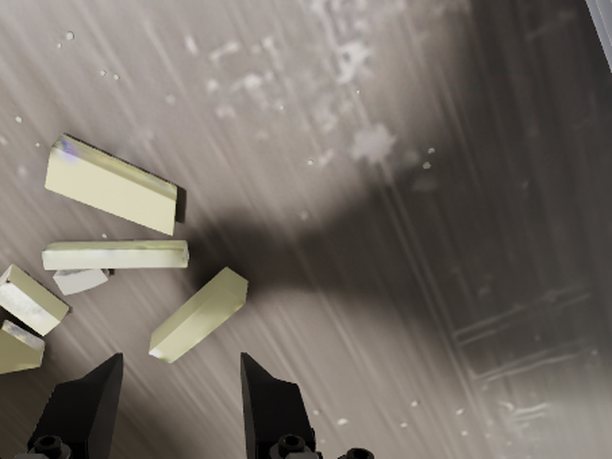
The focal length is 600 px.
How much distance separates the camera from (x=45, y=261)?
0.709ft

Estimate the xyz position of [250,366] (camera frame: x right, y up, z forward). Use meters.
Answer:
(-0.017, -0.038, 0.165)

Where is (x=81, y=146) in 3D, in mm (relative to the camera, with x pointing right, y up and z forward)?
(-80, 29, 202)

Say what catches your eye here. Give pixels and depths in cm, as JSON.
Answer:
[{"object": "pale yellow chunk", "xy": [30, 348], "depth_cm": 23.9}]

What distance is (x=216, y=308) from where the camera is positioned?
23.6 cm

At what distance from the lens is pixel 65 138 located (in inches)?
7.88

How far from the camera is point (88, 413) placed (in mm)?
128

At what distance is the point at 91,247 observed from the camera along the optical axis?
219 mm

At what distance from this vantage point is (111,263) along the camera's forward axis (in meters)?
0.222

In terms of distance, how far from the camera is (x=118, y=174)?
0.201m

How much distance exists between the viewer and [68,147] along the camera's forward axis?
196 mm
